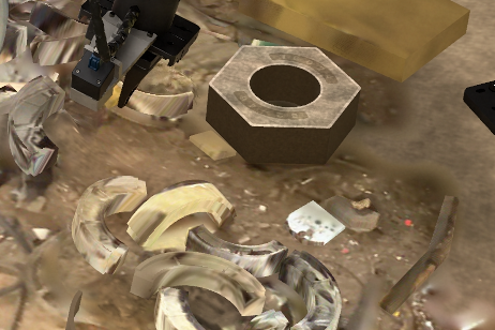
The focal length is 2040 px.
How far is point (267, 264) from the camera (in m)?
1.820
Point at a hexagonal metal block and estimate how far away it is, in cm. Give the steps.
Position in the image: (317, 118)
Endpoints: (206, 102), (357, 107)
Size in the image = sqrt((357 - 206)^2 + (107 - 102)^2) = 151 px
Real size: about 14.7 cm
Depth = focal length * real size / size in the image = 2040 * 14.7 / 151 = 198.6 cm
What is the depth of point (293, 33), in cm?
212.7
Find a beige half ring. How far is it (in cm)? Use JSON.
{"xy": [107, 200], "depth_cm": 183.1}
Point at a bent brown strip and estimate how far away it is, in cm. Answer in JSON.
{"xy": [414, 276], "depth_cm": 183.9}
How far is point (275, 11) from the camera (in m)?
2.125
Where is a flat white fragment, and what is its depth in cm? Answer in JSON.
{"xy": [317, 231], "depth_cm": 188.1}
